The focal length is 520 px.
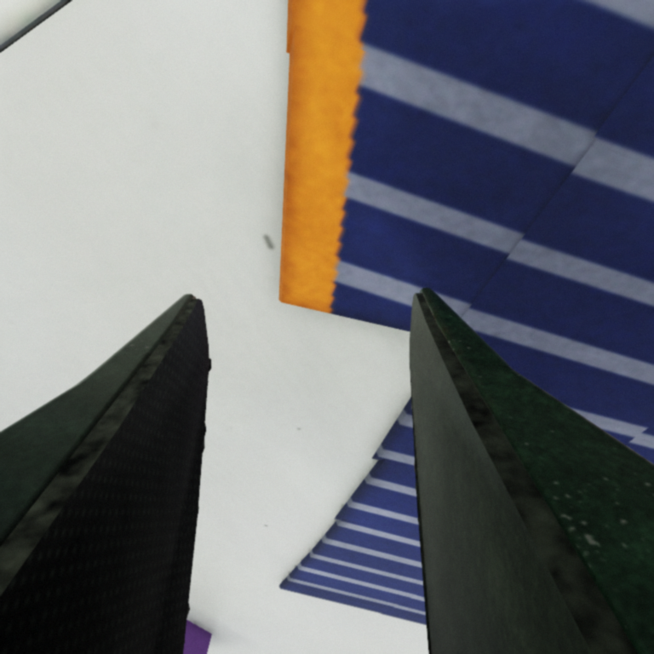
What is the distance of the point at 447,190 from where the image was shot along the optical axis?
119 mm

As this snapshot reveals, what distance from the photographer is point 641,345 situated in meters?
0.146

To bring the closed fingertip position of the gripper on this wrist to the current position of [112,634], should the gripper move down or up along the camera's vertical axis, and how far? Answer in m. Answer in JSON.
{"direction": "down", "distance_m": 0.023}

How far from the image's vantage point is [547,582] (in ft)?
0.118

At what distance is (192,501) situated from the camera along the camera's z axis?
77mm

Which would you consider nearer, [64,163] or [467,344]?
[467,344]

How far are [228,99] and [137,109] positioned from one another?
0.022 meters

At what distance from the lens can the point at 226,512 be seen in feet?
0.925

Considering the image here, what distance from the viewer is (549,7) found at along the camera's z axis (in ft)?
0.297

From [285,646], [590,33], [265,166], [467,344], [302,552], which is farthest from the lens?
[285,646]

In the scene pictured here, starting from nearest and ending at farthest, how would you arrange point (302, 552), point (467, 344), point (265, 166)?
point (467, 344)
point (265, 166)
point (302, 552)

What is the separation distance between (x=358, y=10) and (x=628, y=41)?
4.9 cm

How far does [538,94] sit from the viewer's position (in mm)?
101

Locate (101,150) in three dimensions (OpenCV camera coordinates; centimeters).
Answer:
(-5.6, -4.4, 12.9)

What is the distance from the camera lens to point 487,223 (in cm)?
12.4

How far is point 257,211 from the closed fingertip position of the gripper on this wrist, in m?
0.062

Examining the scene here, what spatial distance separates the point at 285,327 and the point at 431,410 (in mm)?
100

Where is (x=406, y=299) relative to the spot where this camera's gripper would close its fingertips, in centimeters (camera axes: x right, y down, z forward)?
(2.5, -1.5, 5.5)

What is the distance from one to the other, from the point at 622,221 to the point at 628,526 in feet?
0.329

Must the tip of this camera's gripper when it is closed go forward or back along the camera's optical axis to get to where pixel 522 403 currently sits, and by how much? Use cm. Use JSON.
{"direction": "back", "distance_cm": 3.6}

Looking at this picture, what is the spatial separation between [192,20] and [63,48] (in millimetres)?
31

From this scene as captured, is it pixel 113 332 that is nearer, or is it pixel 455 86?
pixel 455 86

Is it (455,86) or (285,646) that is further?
(285,646)

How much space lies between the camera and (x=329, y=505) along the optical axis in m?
0.259

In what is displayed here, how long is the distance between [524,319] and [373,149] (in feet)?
0.215

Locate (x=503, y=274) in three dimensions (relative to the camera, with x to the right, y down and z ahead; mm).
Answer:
(46, -14, 134)

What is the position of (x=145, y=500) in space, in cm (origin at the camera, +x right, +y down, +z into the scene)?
(-2.1, 2.0, 6.0)
